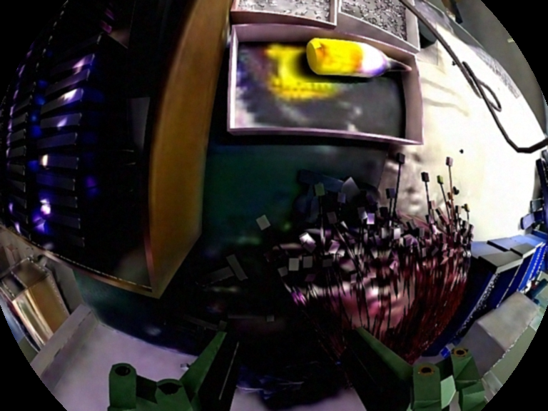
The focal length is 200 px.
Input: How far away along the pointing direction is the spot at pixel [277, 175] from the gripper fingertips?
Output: 1.2 inches
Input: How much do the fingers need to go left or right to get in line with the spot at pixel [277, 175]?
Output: left by 0.3 inches
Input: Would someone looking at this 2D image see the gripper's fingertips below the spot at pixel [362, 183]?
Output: yes
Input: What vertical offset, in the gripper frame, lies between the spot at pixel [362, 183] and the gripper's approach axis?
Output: up by 4.0 inches
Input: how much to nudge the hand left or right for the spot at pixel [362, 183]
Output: right by 2.3 inches
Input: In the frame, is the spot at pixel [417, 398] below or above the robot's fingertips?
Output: below
